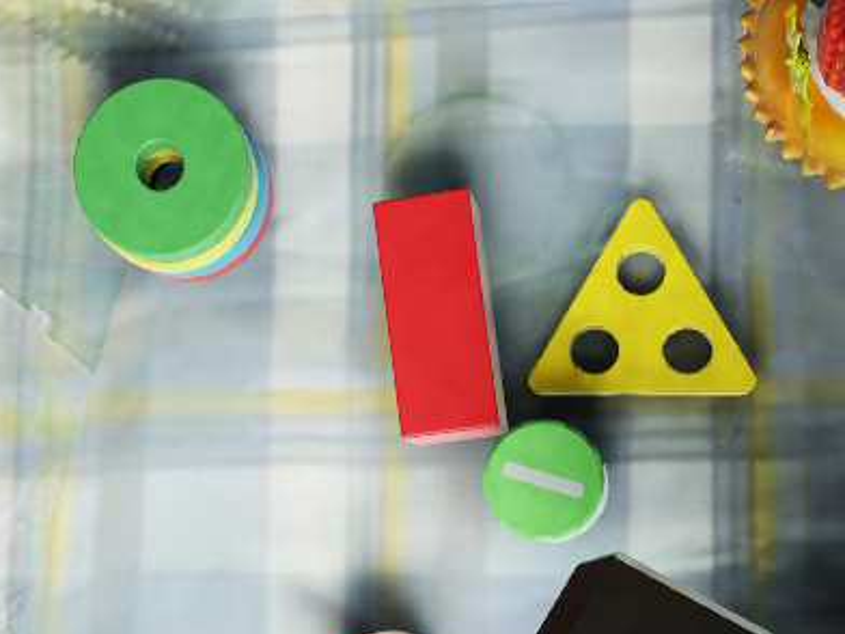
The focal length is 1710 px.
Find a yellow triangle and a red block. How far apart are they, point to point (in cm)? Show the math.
Yellow triangle: at (680, 305), depth ≈ 41.4 cm
Red block: at (438, 343), depth ≈ 40.8 cm
Offset across the image ≈ 6.0 cm
Depth offset = 41.4 - 40.8 = 0.6 cm
Total distance = sqrt(offset across the image^2 + depth offset^2) = sqrt(6.0^2 + 0.6^2) = 6.0 cm
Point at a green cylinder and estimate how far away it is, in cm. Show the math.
Pixel: (557, 460)
Opposite edges: (482, 480), (607, 480)
Size in pixels = 607 - 482 = 125 px
Real size ≈ 2.8 cm
Depth = focal length * real size / size in pixels = 1710 * 2.8 / 125 = 38.3 cm
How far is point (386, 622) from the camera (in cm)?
43.1
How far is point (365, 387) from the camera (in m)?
0.437
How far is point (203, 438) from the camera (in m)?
0.445
